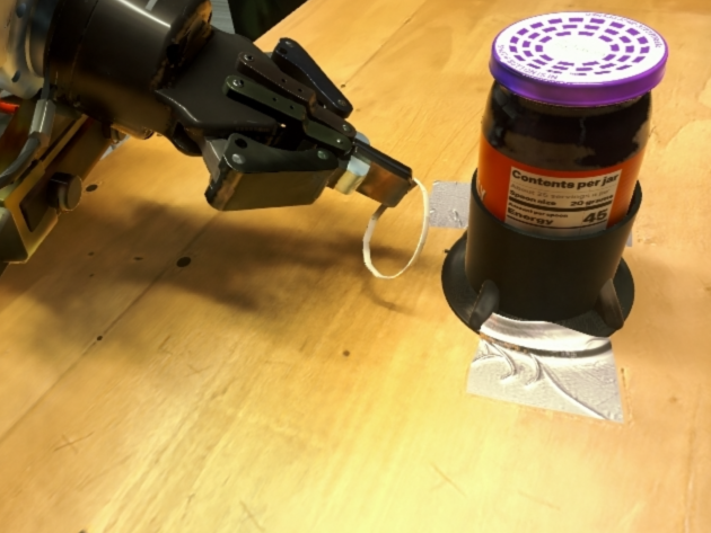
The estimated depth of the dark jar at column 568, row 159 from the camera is 21.9 cm.
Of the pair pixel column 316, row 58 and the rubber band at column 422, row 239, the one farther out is pixel column 316, row 58.
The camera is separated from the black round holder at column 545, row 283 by 26.3 cm.
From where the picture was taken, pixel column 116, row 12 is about 22.4 cm away.
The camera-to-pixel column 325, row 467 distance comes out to 25.2 cm.
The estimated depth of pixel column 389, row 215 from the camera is 36.9 cm.
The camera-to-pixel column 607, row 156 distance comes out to 21.8 cm.
